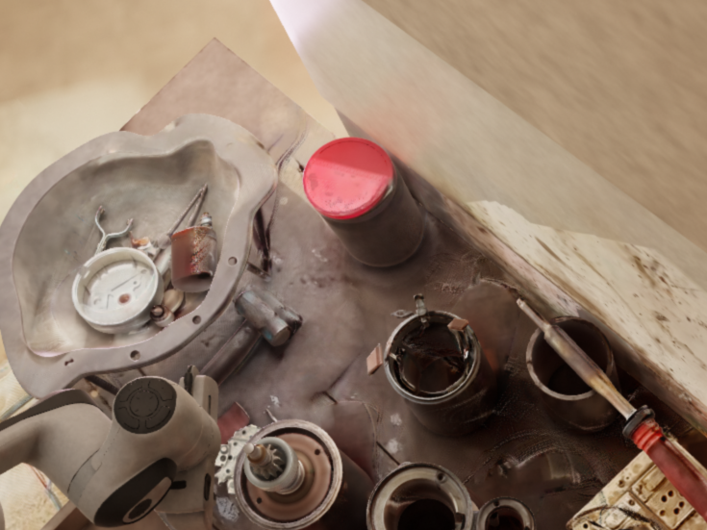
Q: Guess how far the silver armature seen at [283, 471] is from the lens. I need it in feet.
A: Depth: 4.4 feet.
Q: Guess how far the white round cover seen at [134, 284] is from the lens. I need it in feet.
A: Depth: 5.5 feet.
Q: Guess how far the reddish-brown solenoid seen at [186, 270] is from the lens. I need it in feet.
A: Depth: 5.3 feet.
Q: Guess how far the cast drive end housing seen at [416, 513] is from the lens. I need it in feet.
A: Depth: 4.7 feet.
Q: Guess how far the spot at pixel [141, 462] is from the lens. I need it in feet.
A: Depth: 4.4 feet.
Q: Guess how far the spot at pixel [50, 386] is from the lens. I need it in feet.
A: Depth: 5.1 feet.
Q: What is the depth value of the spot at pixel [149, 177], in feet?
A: 5.6 feet, roughly.
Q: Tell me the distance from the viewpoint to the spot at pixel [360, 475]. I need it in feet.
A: Depth: 5.0 feet.
